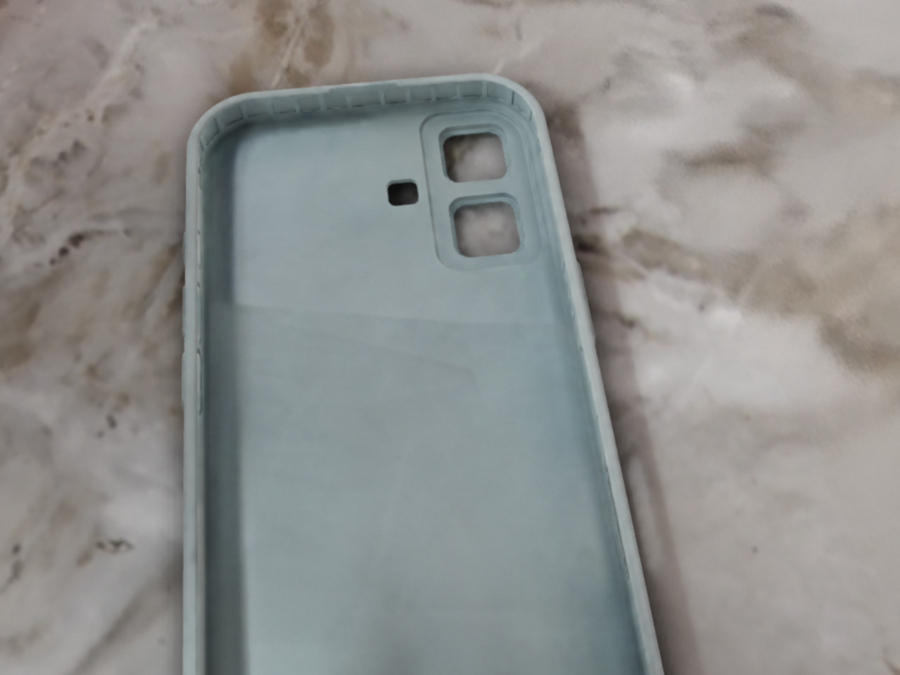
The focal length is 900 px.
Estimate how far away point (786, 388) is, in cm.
17.8
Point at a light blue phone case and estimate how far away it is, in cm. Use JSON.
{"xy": [367, 554], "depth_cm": 15.7}
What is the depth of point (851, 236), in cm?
19.5
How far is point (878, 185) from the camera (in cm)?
20.2
